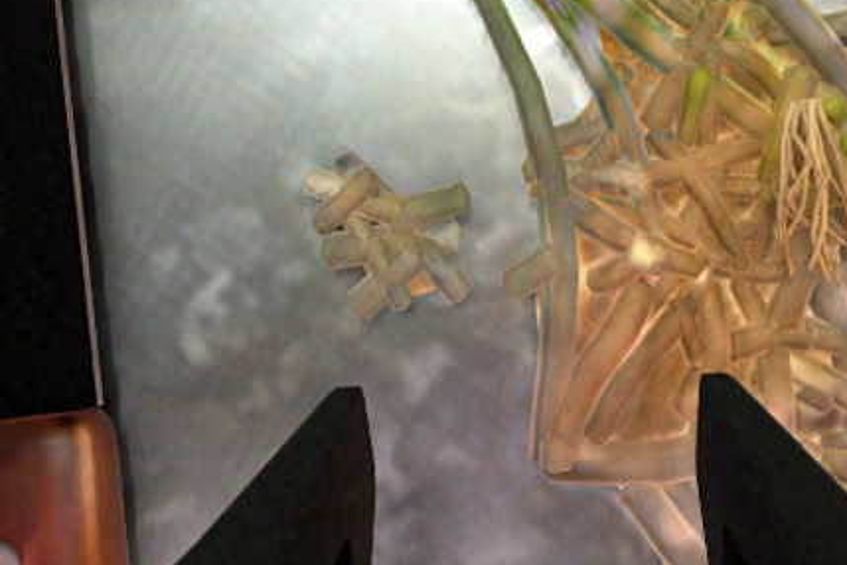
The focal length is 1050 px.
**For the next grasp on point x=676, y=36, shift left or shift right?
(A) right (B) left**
(A)

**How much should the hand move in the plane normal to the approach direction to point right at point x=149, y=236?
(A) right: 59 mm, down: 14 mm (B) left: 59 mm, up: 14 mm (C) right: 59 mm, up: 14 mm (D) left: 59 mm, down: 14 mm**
(D)

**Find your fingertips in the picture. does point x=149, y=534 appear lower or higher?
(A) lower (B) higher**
(A)

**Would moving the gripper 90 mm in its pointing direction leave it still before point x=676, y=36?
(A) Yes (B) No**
(B)

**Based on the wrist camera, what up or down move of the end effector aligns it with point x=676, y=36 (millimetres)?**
Up: 16 mm.

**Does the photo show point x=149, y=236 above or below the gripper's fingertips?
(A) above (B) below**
(A)

